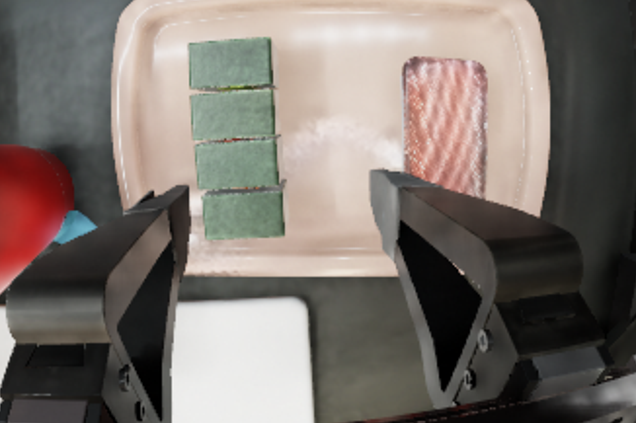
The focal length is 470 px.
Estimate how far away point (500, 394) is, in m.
0.07
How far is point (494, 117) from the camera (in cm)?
21.4
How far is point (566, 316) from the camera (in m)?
0.07
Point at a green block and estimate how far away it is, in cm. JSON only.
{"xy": [238, 112], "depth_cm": 19.2}
